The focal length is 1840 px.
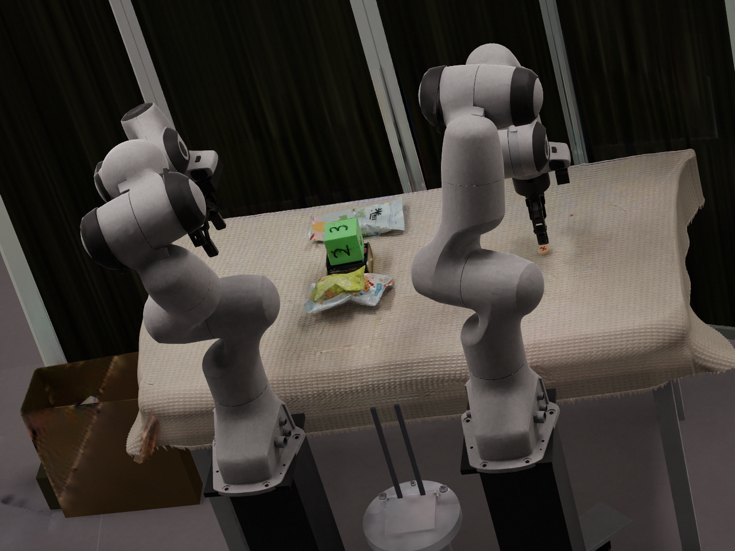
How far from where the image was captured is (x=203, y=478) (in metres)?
3.995

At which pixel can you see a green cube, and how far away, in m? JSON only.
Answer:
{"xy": [345, 235], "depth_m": 3.885}

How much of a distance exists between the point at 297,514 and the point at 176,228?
0.779m

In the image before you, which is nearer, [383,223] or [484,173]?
[484,173]

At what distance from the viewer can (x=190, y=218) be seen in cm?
309.2

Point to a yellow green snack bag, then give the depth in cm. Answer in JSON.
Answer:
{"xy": [348, 281], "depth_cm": 383.3}

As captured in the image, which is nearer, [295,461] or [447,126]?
[447,126]

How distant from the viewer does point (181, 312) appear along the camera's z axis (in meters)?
3.211

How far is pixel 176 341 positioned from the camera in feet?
11.131

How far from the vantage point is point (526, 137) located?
3.579 meters

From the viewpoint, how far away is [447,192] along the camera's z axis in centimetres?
320.3

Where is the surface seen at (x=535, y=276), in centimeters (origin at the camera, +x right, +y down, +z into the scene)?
(29.3, 0.2, 321.5)

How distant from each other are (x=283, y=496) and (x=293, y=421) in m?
0.149

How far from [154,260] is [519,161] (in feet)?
2.701

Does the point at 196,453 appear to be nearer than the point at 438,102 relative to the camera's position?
No

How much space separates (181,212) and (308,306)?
814 mm

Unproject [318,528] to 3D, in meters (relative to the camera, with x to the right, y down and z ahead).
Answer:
(-0.098, 0.508, 3.687)

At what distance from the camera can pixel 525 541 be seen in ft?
11.781

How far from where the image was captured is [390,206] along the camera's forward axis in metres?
4.103
